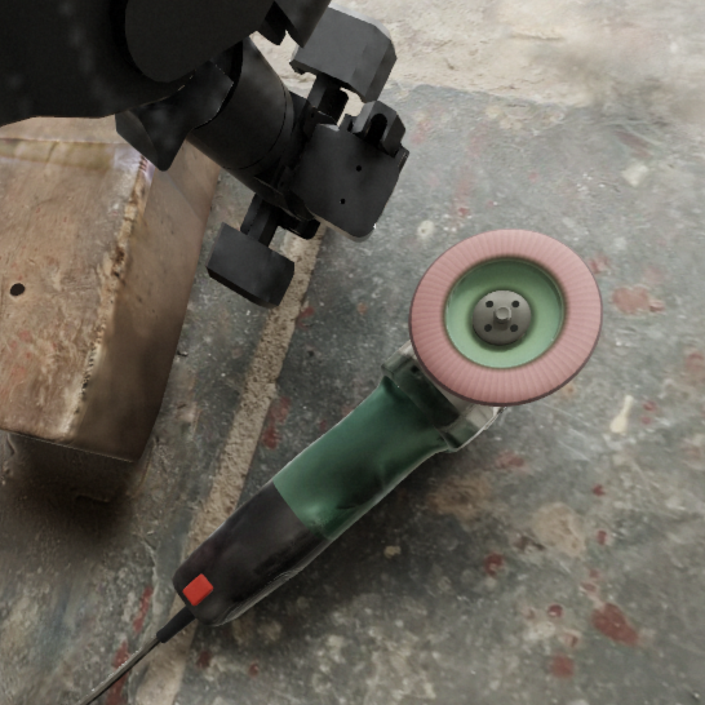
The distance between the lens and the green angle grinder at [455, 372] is 28.4 cm.
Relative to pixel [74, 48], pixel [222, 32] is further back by 3.4 cm.
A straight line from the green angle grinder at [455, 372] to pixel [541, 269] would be 7.4 cm long.
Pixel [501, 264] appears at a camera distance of 30.4 cm.
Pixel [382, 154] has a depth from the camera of 32.3 cm.
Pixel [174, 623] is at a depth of 32.8 cm.
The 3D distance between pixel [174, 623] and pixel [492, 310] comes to 31.3 cm.
